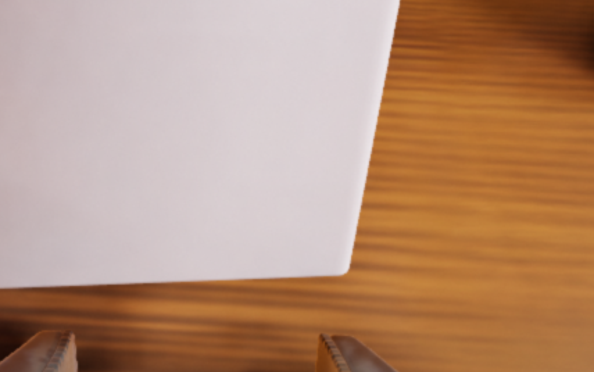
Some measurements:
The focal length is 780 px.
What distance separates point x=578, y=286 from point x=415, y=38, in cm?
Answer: 5.5
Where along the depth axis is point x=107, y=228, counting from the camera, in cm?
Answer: 6.8
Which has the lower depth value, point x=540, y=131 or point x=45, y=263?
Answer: point x=45, y=263
